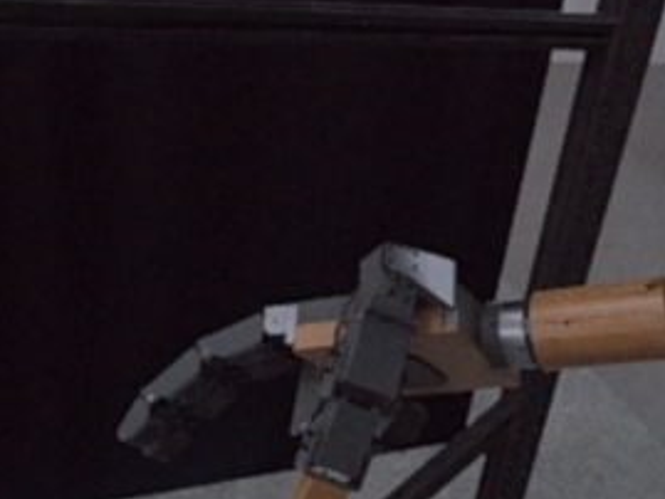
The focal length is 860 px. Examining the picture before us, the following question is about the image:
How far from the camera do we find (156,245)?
1364 mm

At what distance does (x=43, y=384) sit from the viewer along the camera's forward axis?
144.7cm

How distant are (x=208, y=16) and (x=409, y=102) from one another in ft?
1.750

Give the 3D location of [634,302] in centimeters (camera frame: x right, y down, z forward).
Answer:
(18.0, 3.2, 50.1)

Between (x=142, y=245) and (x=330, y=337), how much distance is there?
0.866 meters

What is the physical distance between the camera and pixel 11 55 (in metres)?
1.168

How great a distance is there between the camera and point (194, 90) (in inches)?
49.04

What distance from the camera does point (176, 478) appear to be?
1652mm

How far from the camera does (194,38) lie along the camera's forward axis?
911 millimetres

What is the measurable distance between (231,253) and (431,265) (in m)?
0.957

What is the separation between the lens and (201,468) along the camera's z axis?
1.661 meters

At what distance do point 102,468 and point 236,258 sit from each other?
47.2cm

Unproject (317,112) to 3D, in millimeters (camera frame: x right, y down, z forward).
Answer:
(-21, -218, 1355)

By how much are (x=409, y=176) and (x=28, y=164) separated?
0.603 meters

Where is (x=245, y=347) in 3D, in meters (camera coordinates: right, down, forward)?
(-0.058, 0.067, 0.596)

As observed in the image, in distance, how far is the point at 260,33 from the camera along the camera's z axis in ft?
3.054

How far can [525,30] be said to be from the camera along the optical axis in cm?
104.2
